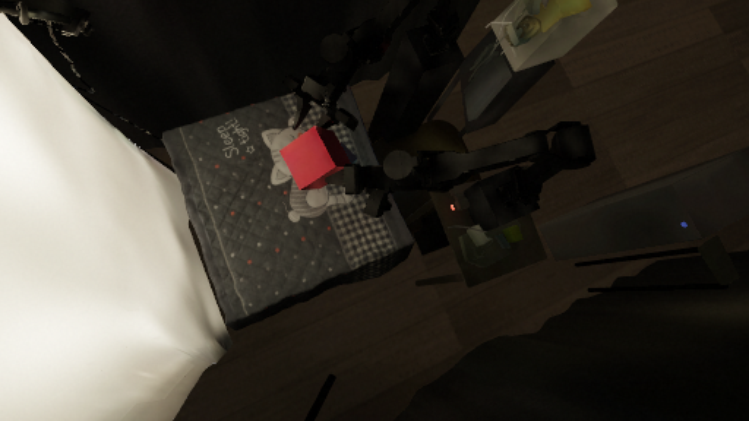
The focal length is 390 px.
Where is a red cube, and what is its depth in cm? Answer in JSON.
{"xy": [316, 157], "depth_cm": 83.8}
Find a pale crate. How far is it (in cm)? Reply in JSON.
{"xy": [569, 29], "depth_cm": 108.1}
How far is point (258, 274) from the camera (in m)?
0.95
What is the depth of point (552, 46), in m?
1.15
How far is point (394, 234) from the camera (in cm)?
102.6
